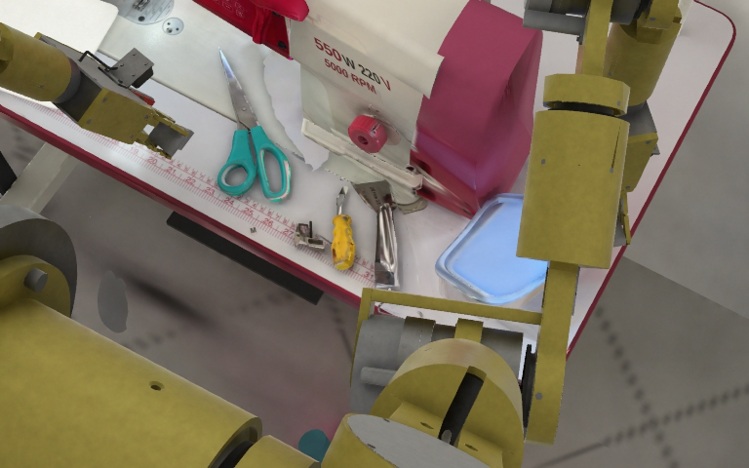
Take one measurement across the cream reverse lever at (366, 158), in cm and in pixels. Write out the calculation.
Actual size ≈ 14.5 cm
Edges: (301, 127), (422, 184)
Apparent size = √((422 − 301)² + (184 − 127)²) = 134 px
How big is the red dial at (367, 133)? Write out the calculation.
Actual size ≈ 4.0 cm
Edges: (352, 122), (383, 145)
Apparent size = √((383 − 352)² + (145 − 122)²) = 39 px
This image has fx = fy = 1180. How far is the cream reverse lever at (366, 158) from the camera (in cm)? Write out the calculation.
Distance = focal length × actual size ÷ apparent size = 1180 × 14.5 ÷ 134 = 127.7 cm
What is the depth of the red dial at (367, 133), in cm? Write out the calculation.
Distance = focal length × actual size ÷ apparent size = 1180 × 4.0 ÷ 39 = 121.0 cm
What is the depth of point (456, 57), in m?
1.087
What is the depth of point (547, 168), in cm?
80.5
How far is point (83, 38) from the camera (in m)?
1.379
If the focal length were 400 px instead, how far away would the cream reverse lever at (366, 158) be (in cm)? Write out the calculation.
Distance = focal length × actual size ÷ apparent size = 400 × 14.5 ÷ 134 = 43.3 cm
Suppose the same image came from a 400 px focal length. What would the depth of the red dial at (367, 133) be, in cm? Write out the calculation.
Distance = focal length × actual size ÷ apparent size = 400 × 4.0 ÷ 39 = 41.0 cm
